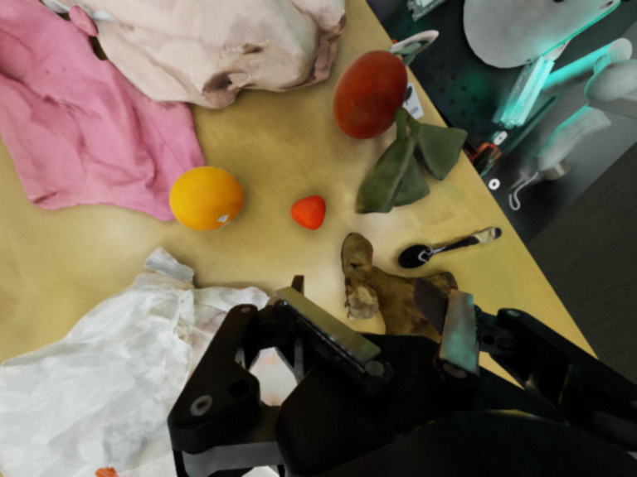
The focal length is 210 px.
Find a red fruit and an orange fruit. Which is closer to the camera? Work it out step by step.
Red fruit: pixel (302, 210), depth ≈ 24.4 cm
Orange fruit: pixel (197, 194), depth ≈ 20.4 cm
Comparison: 20.4 < 24.4
Closer to the camera: orange fruit
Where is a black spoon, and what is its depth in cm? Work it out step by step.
Location: (410, 260)
Edge pixels: (398, 262), (497, 227)
Apparent span = √((497 - 398)² + (262 - 227)²) = 105 px
Physical span ≈ 14.8 cm
Distance from the camera = focal length × physical span / apparent span = 210 × 14.8 / 105 = 29.6 cm
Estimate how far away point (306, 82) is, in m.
0.23
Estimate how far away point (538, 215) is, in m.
0.39
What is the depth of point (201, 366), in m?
0.07
